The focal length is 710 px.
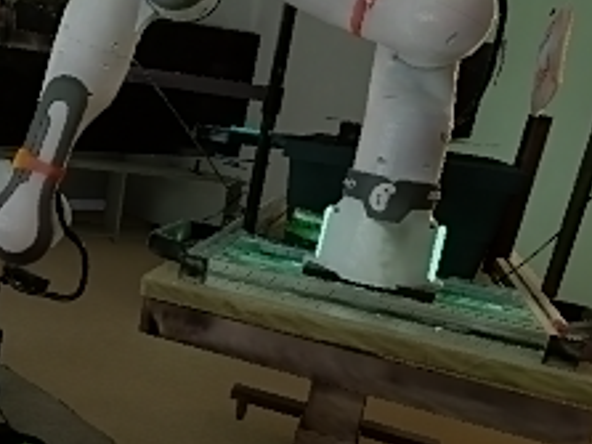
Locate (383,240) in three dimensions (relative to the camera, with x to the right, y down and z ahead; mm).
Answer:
(104, 29, 986)

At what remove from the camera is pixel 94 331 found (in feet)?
8.886

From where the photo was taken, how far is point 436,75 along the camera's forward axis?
1.026 metres

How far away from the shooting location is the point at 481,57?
136.6 centimetres

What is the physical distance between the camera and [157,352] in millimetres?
2633

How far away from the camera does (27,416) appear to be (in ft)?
3.247

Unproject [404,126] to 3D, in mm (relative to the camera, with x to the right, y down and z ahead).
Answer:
(124, -115, 971)

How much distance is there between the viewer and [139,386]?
2.277 metres

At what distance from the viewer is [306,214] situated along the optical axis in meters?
1.116

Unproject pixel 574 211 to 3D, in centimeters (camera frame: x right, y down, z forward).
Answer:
(40.1, -0.7, 122.2)

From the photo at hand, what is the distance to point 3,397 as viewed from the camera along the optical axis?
104.8 cm

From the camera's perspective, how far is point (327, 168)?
1190mm

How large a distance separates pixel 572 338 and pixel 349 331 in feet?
0.832
